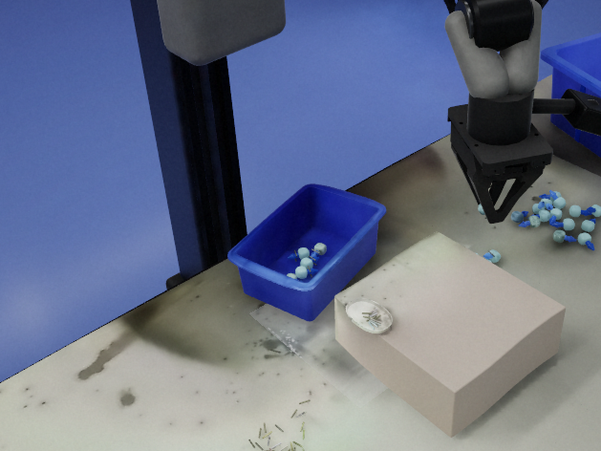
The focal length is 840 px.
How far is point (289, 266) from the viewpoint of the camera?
2.924 ft

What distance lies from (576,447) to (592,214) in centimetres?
32.3

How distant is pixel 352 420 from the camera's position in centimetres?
73.0

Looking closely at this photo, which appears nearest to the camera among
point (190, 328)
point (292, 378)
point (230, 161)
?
point (292, 378)

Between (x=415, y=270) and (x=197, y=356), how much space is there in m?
0.221

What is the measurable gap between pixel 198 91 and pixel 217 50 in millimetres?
186

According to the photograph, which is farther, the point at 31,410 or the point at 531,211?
the point at 531,211

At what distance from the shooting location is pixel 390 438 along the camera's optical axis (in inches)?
28.09

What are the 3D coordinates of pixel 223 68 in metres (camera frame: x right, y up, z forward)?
(-0.121, 0.246, 1.313)

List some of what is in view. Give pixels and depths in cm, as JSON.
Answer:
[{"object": "blue plastic bin", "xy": [324, 224], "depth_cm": 93.0}, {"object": "pale pinkish-beige box", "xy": [478, 334], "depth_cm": 72.2}, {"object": "oval dish", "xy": [359, 303], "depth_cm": 75.7}]

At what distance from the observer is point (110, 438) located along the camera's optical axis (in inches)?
28.65

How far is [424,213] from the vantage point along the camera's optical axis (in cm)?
95.5

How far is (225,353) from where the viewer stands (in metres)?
0.800

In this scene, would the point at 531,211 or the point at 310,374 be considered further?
the point at 531,211

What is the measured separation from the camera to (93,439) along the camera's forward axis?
0.728 meters

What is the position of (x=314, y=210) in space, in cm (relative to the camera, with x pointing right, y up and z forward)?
(1.6, 1.6, 92.9)

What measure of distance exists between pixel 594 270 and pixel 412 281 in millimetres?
213

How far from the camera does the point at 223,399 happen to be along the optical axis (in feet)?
2.478
